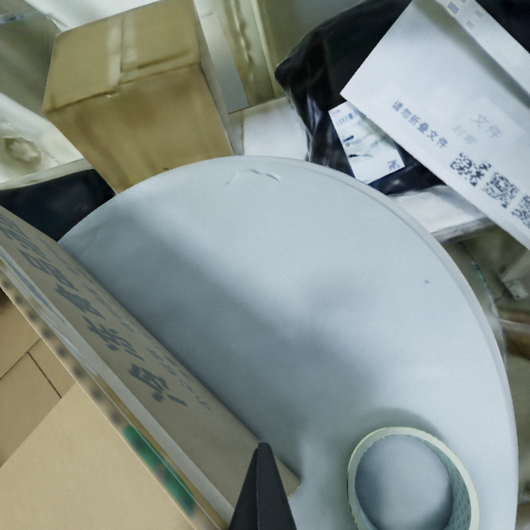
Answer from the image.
Prompt: Is the spot at (396, 514) positioned less than 5.7 inches from the arm's fingertips? (yes/no)
Response: no

Prompt: Must the end effector translate rightward to align with the spot at (26, 411)? (yes/no)
Response: no

Prompt: I need to line up with the spot at (423, 405). How far sideways?
Response: right 5.6 inches

